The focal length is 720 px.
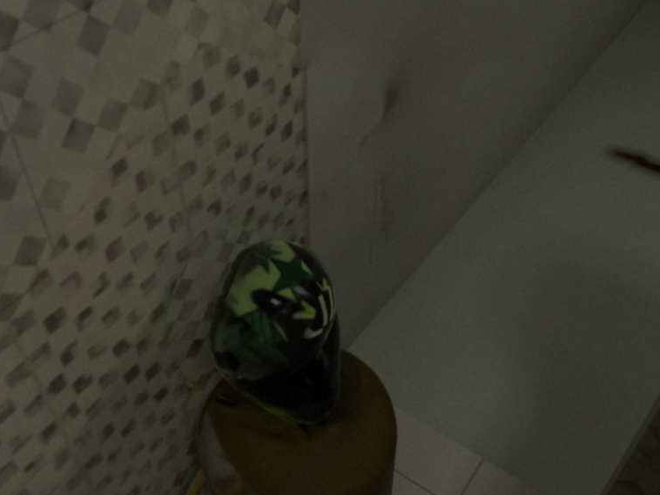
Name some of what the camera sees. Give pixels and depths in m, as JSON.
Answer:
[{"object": "helmet", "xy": [274, 297], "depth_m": 1.077}]

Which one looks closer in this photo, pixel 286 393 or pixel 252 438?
pixel 286 393

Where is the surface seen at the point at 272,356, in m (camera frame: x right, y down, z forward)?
(-0.088, 0.167, 1.108)

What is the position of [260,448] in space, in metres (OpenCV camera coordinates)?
(-0.122, 0.355, 1.272)

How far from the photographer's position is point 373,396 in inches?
53.08

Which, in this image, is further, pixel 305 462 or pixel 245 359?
pixel 305 462

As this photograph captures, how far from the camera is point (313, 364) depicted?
46.73 inches

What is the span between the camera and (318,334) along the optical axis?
1.114 meters

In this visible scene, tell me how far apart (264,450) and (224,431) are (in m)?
0.086

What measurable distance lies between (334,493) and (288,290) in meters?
0.384

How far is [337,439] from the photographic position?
4.205 ft

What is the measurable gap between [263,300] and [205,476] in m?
0.430

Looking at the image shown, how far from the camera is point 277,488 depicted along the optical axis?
1224 millimetres

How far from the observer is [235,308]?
1.090 metres

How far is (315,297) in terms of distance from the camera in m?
1.105

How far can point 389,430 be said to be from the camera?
1.316 metres

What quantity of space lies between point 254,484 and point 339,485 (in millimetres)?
146

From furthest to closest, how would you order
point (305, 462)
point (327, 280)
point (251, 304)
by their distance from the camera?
point (305, 462)
point (327, 280)
point (251, 304)
